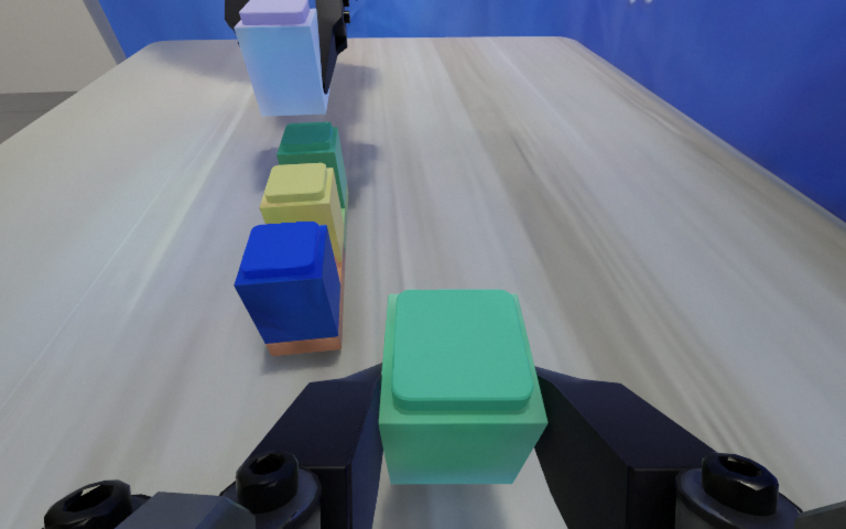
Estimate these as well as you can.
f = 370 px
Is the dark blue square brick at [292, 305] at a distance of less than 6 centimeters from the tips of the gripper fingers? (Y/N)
N

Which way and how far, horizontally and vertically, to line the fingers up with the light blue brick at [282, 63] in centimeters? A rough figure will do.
7 centimeters left, 11 centimeters up

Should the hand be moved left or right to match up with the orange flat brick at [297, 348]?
Left

